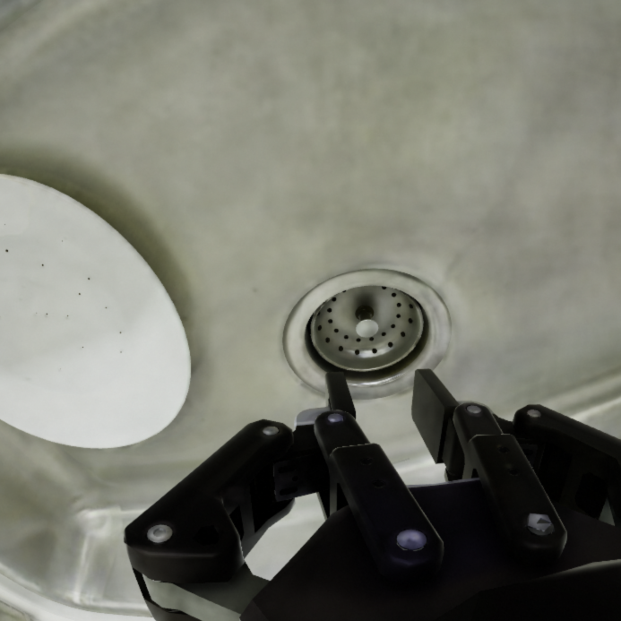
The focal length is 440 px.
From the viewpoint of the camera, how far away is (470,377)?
0.313m

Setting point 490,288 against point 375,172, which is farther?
point 490,288

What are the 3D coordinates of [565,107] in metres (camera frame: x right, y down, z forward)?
(0.136, -0.109, 0.191)

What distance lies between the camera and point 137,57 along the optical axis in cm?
17.8

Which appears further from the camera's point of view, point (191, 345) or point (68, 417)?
point (68, 417)

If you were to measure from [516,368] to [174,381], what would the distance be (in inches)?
9.74

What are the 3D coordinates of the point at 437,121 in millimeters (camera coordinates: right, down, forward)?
(64, -95, 202)

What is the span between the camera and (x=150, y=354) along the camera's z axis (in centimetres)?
27.4

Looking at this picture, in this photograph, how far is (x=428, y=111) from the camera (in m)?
0.199

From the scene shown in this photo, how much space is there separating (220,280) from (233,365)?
70 mm

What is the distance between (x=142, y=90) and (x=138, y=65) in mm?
13

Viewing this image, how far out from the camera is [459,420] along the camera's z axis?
0.120 metres

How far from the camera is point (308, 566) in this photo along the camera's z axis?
2.79 inches

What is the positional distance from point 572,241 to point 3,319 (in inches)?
15.36

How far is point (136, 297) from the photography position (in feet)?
0.804

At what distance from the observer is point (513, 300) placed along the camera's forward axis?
271mm

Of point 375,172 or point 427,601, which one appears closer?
point 427,601
